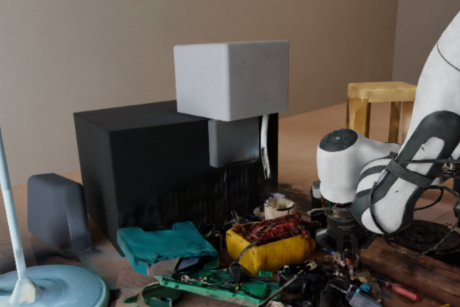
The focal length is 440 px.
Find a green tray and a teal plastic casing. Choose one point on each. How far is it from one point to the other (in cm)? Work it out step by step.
Green tray: at (255, 303), depth ~ 98.4 cm
Teal plastic casing: at (161, 259), depth ~ 116.8 cm
Offset in the image plane ~ 23.4 cm
Depth offset = 116.8 - 98.4 = 18.4 cm
Total distance = sqrt(offset in the image plane**2 + depth offset**2) = sqrt(23.4**2 + 18.4**2) = 29.8 cm
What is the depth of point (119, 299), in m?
1.167
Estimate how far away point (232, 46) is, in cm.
129.8
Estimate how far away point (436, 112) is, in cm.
62.0
